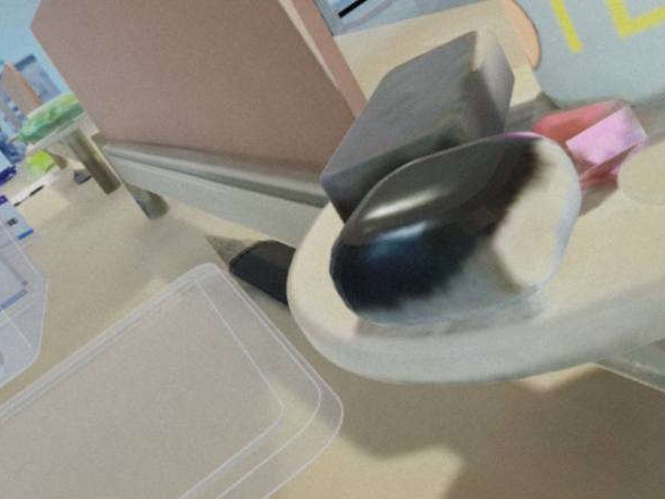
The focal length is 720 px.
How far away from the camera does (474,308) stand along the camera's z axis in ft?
0.507

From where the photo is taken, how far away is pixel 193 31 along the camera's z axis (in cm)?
41.0

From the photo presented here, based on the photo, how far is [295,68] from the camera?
0.326 meters

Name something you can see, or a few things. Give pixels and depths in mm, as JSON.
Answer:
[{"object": "clear plastic box lid", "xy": [227, 367], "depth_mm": 551}, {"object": "green pack", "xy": [43, 117], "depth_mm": 1373}, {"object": "computer mouse", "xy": [401, 273], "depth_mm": 158}]

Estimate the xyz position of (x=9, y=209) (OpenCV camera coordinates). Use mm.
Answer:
(-663, -82, 1491)

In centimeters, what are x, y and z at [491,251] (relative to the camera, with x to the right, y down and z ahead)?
(3.3, 0.0, 14.7)

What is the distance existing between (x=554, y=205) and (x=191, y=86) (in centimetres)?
37.8

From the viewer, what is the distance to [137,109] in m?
0.698

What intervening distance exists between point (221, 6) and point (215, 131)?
0.168 meters

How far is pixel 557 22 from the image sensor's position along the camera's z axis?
207 millimetres

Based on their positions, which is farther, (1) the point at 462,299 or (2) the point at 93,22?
(2) the point at 93,22

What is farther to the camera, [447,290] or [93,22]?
[93,22]

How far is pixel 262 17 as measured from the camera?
32.0 centimetres

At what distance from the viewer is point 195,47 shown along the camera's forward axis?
425 millimetres

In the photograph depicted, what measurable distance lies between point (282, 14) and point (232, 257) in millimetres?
491

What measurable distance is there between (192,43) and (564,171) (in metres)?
0.314

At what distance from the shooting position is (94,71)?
75.8 centimetres

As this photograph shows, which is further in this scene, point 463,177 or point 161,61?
point 161,61
